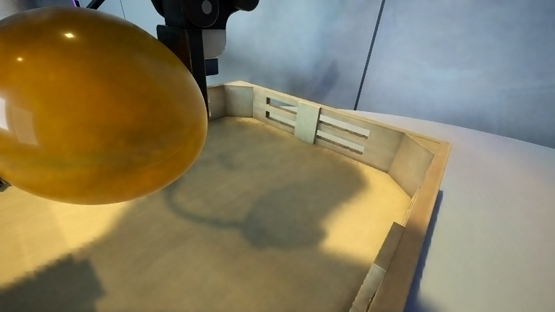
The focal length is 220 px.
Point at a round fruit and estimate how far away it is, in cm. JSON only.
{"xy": [103, 74], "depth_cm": 5.0}
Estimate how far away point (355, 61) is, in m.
0.971
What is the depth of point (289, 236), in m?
0.156
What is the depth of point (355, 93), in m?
1.026
